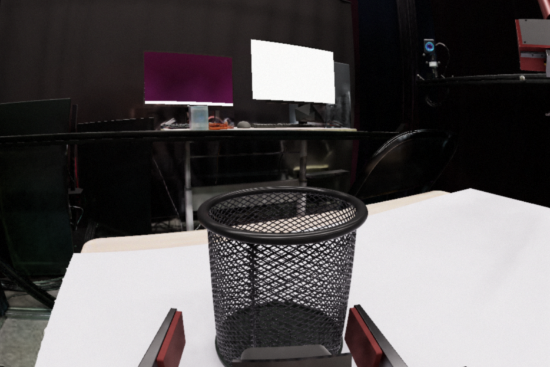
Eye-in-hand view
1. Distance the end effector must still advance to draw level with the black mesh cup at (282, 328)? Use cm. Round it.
about 4 cm
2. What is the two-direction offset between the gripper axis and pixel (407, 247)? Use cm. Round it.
right 18 cm, then down 2 cm
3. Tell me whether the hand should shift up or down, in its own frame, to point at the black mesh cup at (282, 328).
down
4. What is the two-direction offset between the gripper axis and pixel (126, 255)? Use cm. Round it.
left 14 cm, then down 2 cm
